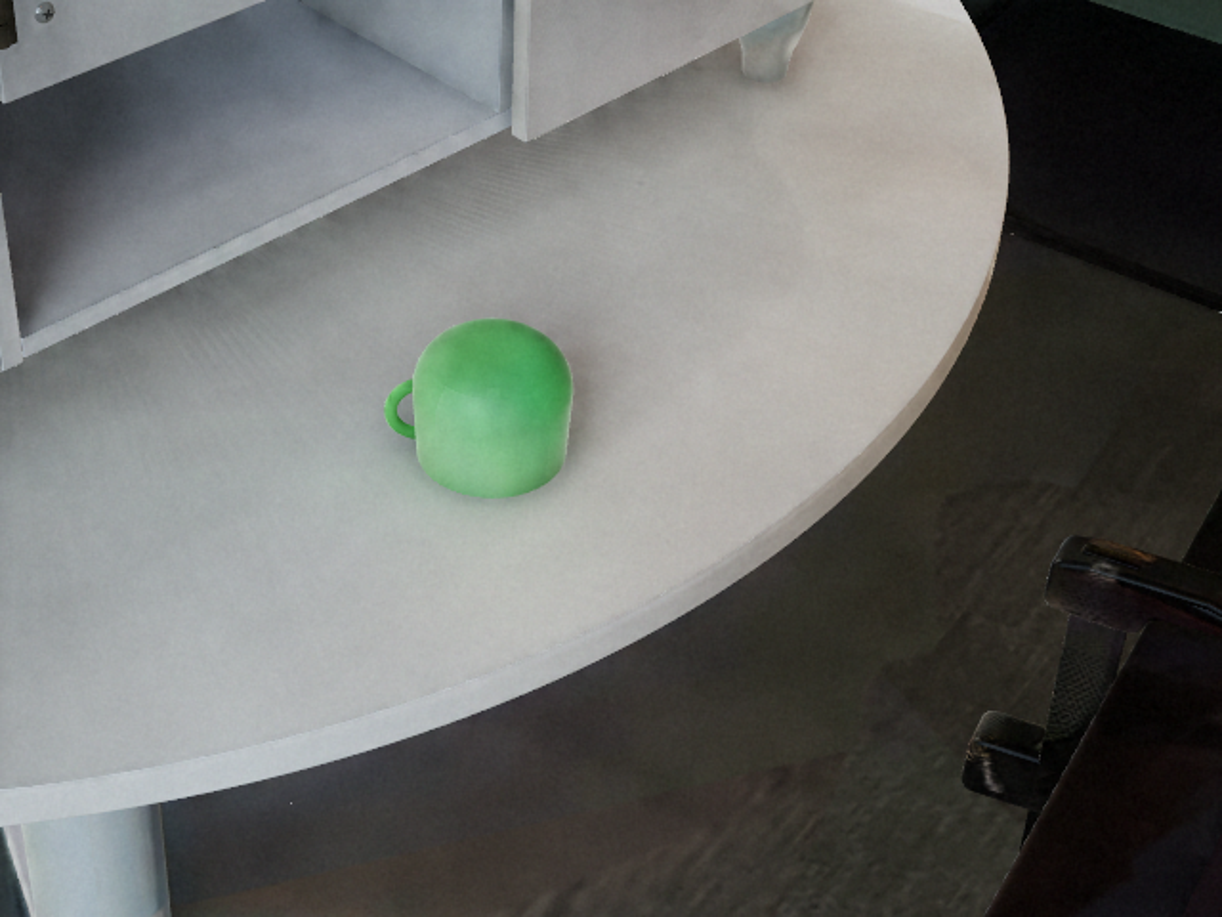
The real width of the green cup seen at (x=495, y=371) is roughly seven centimetres.
